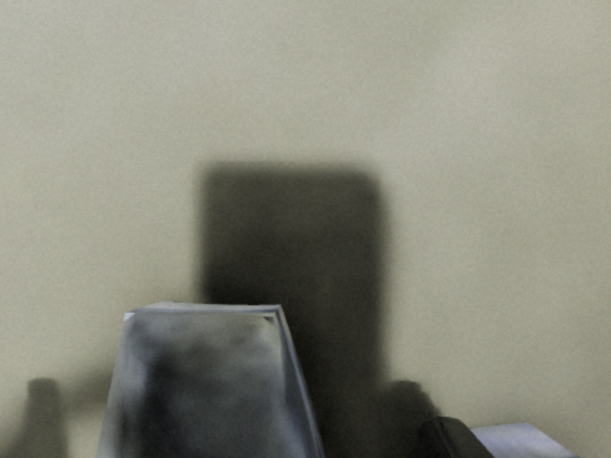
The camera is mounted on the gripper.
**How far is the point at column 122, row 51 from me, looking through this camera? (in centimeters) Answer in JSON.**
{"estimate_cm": 12.2}

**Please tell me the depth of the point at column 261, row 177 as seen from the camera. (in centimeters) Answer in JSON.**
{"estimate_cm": 12.9}

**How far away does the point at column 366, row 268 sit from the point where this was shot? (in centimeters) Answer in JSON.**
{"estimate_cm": 13.4}

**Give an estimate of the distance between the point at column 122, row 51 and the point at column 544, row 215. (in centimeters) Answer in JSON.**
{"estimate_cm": 8.5}

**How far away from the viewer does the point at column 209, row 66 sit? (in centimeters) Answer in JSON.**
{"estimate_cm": 12.5}

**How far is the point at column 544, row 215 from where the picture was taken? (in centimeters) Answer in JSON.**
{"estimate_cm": 13.8}

